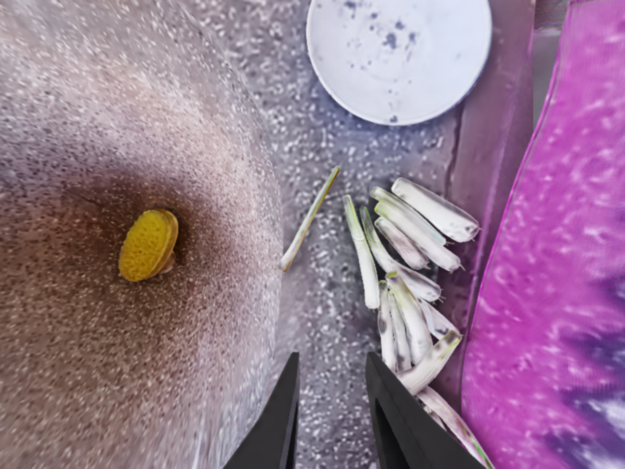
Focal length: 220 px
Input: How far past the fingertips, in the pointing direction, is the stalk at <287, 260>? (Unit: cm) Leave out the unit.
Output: 5.8
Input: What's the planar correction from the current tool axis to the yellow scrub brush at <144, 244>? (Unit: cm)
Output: 26.8 to the left / 5.7 down
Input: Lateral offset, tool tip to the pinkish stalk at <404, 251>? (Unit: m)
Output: 0.049 to the right
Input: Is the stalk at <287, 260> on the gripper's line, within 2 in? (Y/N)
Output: Y
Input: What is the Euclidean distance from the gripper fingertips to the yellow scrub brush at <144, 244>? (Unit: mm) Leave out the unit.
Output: 370
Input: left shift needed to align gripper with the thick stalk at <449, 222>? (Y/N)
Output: N
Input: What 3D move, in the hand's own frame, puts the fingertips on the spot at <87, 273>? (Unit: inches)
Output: 14.4 to the left / 4.0 down / 9.5 forward
